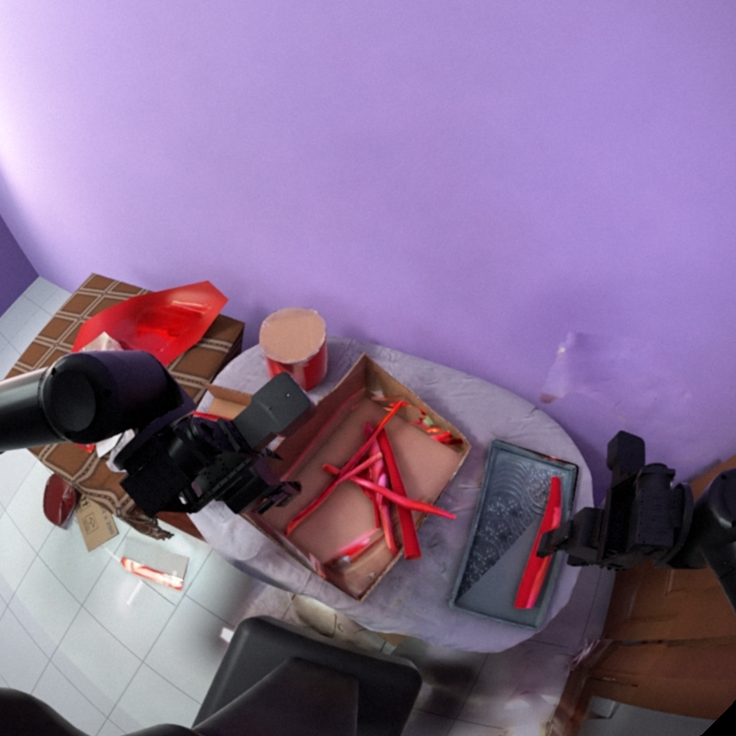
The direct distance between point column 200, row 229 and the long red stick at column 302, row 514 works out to 27 inches.
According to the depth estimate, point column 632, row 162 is 14 inches from the camera.
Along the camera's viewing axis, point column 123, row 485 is 10 inches out.
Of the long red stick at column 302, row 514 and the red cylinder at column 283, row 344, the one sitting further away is the red cylinder.
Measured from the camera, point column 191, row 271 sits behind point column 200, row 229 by 6 inches.
